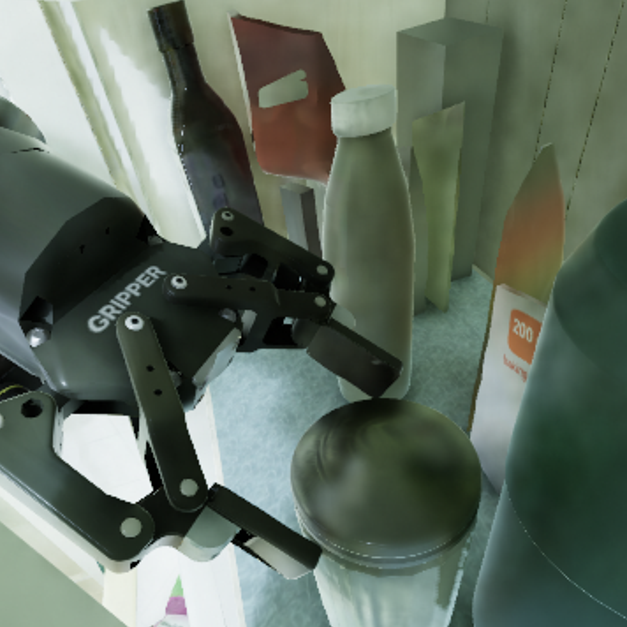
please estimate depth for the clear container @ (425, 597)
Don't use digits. six inches
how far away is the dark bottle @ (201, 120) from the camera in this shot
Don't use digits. fifteen inches
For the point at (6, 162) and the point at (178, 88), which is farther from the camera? the point at (178, 88)
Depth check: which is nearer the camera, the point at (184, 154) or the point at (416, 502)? the point at (416, 502)
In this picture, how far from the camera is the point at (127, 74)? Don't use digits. sixteen inches
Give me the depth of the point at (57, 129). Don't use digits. fourteen inches
